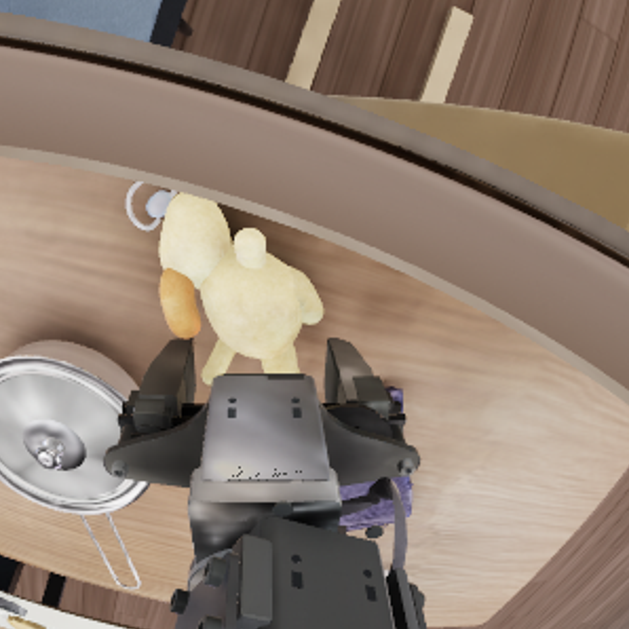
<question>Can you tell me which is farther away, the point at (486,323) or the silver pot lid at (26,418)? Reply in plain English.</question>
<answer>I'd go with the point at (486,323).</answer>
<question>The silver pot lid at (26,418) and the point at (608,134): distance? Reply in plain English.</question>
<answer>They're about 23.6cm apart.</answer>
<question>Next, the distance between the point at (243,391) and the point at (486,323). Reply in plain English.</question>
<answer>approx 15.7cm</answer>
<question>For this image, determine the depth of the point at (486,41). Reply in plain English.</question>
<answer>About 78.3cm from the camera.</answer>
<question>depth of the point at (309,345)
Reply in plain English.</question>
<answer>Around 22.8cm.</answer>
